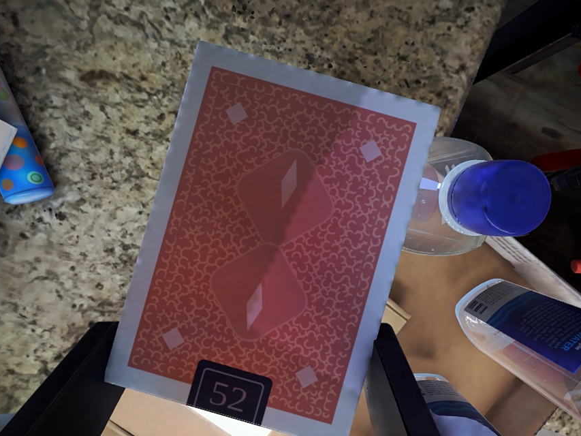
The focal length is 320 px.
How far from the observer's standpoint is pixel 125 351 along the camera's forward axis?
0.265ft

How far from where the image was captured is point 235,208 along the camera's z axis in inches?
3.19

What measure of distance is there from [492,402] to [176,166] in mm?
390

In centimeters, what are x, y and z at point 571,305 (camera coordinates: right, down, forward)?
(20.2, 6.3, 23.0)

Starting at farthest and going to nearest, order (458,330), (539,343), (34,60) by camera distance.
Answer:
(458,330), (34,60), (539,343)

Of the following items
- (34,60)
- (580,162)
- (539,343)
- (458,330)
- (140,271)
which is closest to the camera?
(140,271)

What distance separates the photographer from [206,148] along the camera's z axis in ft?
0.266

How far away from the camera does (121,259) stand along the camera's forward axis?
284mm

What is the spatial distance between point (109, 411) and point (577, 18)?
0.798 meters

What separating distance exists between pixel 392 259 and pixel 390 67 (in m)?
0.265

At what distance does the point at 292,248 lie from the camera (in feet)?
0.266

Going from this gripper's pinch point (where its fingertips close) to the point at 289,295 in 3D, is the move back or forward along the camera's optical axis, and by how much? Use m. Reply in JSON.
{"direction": "back", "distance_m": 0.020}

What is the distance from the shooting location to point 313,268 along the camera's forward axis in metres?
0.081

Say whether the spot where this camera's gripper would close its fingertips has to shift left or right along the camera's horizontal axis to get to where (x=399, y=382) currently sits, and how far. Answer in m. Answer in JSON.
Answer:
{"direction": "right", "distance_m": 0.037}

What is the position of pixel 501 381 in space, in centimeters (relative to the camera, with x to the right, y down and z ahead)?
(21.2, 16.4, 32.0)

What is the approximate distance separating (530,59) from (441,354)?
398 mm

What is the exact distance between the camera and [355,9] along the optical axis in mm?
285

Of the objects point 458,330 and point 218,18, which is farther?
point 458,330

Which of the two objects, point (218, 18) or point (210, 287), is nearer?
point (210, 287)

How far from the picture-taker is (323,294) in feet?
0.267

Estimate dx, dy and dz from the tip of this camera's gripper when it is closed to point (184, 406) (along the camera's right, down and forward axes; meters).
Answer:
(-0.077, 0.125, 0.168)

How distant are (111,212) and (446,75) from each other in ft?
1.088

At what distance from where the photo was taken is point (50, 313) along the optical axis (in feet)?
0.927

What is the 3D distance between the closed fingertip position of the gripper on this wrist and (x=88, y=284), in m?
0.250

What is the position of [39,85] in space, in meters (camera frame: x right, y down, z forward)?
(-0.216, -0.114, 0.268)

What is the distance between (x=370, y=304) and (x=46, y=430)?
7.4 centimetres

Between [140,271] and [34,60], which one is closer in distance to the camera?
[140,271]
